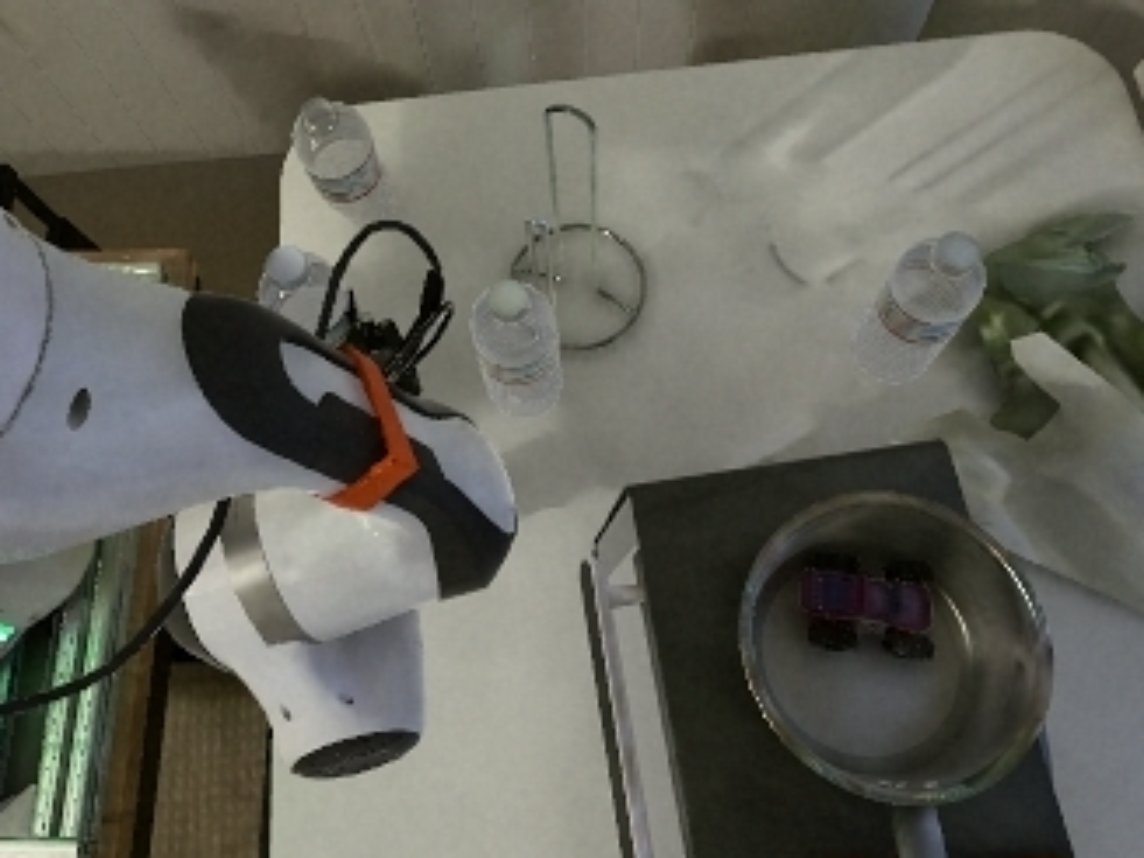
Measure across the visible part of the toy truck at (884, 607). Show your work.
True size ≈ 7.5 cm
Endpoints: (797, 599), (933, 612)
Size in pixels = sqrt((933 - 797)^2 + (612 - 599)^2) = 137 px
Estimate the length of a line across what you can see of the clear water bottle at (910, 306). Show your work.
True size ≈ 6.4 cm
Endpoints: (882, 284), (951, 337)
Size in pixels = sqrt((951 - 882)^2 + (337 - 284)^2) = 87 px
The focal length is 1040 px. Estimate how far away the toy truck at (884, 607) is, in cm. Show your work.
Distance from the camera = focal length * true size / size in pixels = 1040 * 7.5 / 137 = 56.9 cm
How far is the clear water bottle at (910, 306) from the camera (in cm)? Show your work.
Distance from the camera = focal length * true size / size in pixels = 1040 * 6.4 / 87 = 76.5 cm
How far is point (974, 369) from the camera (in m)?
0.874
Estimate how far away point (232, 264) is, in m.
1.815
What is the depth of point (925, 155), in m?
0.955
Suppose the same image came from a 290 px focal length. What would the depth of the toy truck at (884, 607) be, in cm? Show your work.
Distance from the camera = focal length * true size / size in pixels = 290 * 7.5 / 137 = 15.9 cm
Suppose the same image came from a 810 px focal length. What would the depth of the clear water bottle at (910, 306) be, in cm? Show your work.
Distance from the camera = focal length * true size / size in pixels = 810 * 6.4 / 87 = 59.6 cm
